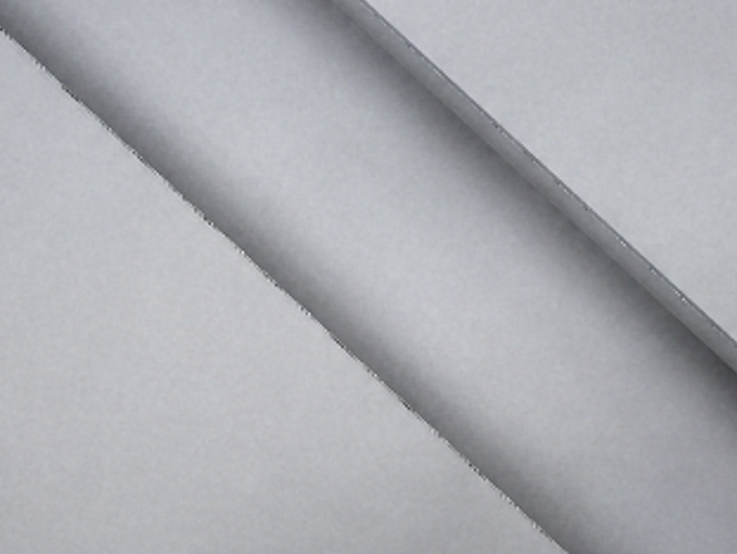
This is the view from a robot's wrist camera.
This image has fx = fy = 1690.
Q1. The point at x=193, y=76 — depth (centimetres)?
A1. 12.0 centimetres

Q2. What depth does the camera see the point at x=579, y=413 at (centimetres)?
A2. 11.8 centimetres

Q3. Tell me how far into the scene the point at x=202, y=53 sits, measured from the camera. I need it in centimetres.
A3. 12.0 centimetres

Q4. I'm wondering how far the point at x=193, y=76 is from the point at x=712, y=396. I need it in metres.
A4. 0.043 metres

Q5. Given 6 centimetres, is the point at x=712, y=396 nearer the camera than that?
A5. no

